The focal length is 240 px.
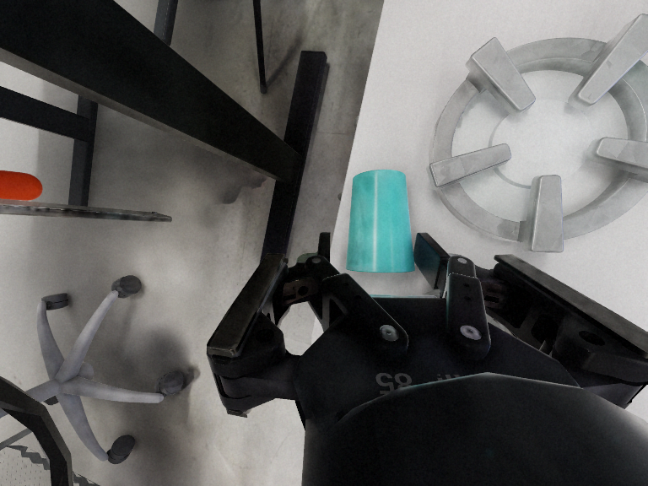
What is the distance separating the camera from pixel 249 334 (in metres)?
0.077

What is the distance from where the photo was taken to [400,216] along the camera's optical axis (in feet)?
0.504

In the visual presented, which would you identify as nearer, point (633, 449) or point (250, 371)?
point (633, 449)

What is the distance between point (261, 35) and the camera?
562 millimetres

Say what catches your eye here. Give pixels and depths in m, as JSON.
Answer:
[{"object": "teal cup", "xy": [392, 249], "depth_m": 0.149}, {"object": "office chair", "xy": [69, 387], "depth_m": 0.731}]

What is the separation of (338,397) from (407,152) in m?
0.178

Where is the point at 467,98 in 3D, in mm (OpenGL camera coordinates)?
(99, 100, -163)

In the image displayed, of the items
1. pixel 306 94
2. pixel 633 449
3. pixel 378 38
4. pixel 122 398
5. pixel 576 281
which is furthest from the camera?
pixel 122 398

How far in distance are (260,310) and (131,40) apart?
0.978 ft

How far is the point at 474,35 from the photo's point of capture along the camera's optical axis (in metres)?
0.170

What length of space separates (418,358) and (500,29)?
0.229 m

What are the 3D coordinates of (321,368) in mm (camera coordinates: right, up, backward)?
(-1, -37, -70)

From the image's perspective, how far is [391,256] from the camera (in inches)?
5.85

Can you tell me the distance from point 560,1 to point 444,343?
0.240 metres

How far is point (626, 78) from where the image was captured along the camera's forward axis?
0.142 meters

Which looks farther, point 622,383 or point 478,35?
point 478,35

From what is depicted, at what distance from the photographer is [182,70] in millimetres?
274

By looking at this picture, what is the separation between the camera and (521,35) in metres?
0.163
